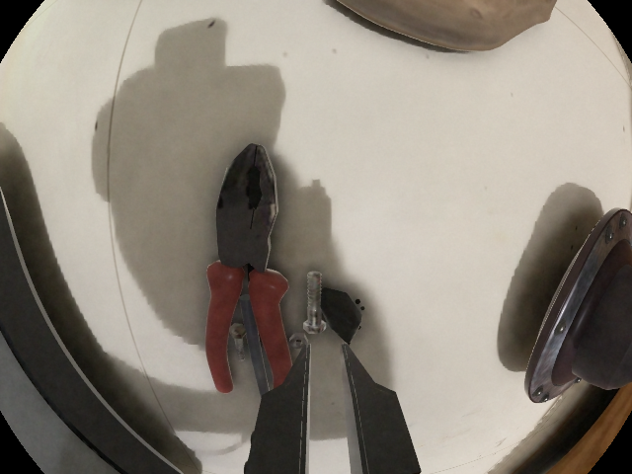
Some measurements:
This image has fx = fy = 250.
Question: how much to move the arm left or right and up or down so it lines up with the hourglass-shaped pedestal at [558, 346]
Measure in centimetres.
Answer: right 17.6cm; down 3.9cm

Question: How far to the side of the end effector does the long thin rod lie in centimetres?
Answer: left 4.5cm

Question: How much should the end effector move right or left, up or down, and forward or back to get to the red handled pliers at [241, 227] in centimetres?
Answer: left 4.3cm; up 3.9cm; forward 4.5cm

